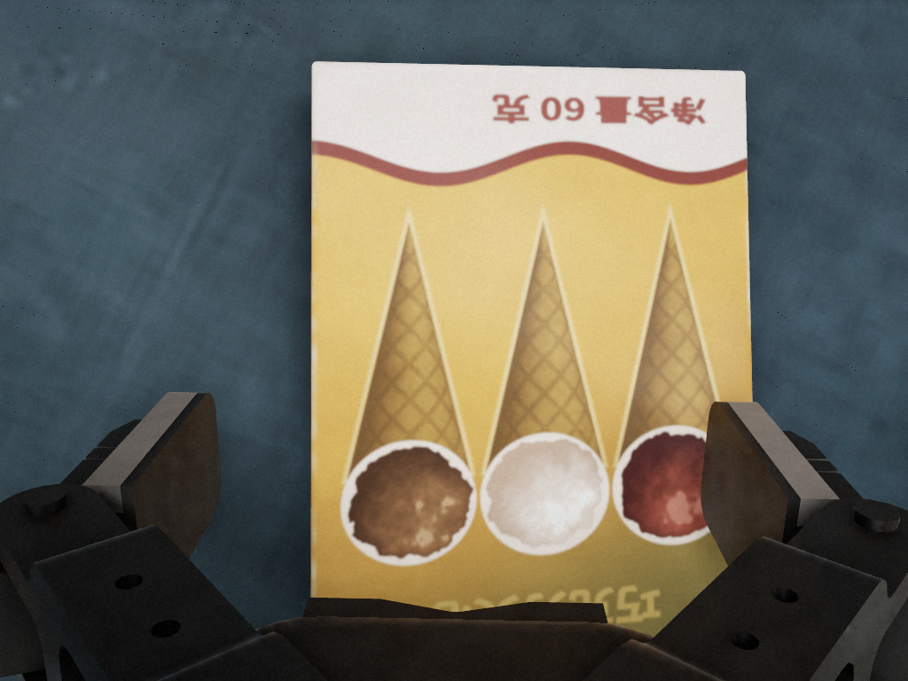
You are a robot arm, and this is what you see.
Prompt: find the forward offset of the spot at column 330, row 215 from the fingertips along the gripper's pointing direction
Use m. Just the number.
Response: 0.017

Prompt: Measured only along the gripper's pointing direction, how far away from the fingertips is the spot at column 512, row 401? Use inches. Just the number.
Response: 0.4

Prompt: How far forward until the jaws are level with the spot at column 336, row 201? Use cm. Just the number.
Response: 1.8

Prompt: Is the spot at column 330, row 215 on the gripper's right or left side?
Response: left

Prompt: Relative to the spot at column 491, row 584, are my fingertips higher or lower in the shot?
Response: higher

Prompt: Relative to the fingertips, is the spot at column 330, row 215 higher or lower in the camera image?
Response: higher

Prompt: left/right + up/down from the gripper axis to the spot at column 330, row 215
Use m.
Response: 0.025 left and 0.037 up

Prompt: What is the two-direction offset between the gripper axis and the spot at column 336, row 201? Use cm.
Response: 2.4 left and 3.9 up

